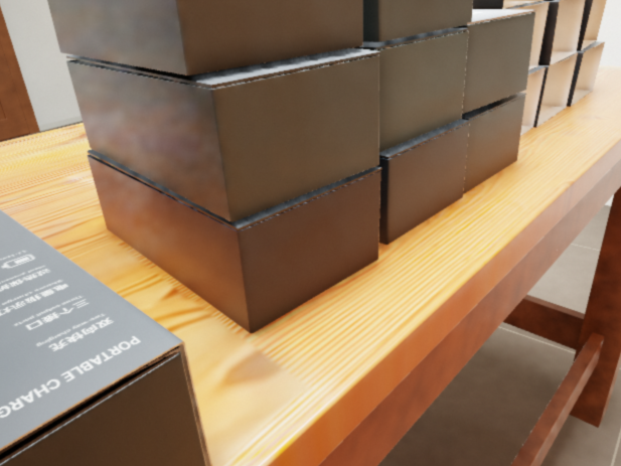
- what is distance of the carton at (344, 238) to the camera
Use inches.
= 10.4
- Less than 60 inches from the camera: is that where the box at (554, 97) is?
= Yes.
- Is it the spot at pixel (144, 258) or the spot at pixel (210, 10) that's farther from the camera?
= spot at pixel (144, 258)
- Give me the range from the camera to the spot at pixel (593, 415). Use inches.
= 40.5
- From this vantage point, how far off is the spot at pixel (511, 383) in inches?
= 45.6
- If I drew a straight line from the carton at (344, 238) to the box at (554, 97), how long would it be in inches?
= 18.0
